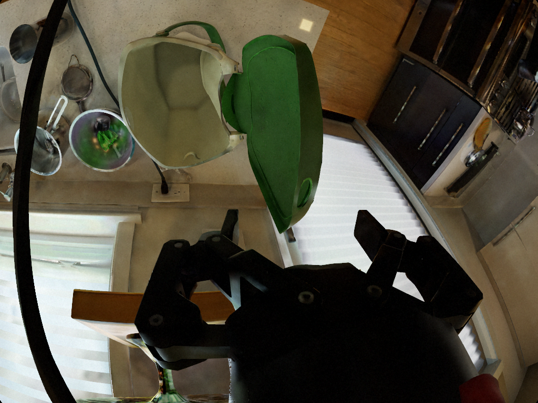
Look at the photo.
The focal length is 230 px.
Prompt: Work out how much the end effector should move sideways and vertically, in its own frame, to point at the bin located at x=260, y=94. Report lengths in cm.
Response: left by 2.5 and up by 9.8

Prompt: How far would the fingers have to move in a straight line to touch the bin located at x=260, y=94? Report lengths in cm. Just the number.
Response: 21.2

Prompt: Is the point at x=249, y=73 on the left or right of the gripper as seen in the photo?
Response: left

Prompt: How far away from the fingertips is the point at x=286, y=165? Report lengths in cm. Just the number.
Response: 16.3

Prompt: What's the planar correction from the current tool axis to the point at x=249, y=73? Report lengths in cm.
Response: left by 4.1 and up by 13.2

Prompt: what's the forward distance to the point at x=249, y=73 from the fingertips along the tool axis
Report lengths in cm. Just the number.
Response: 19.3

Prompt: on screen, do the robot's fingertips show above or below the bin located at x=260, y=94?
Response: below

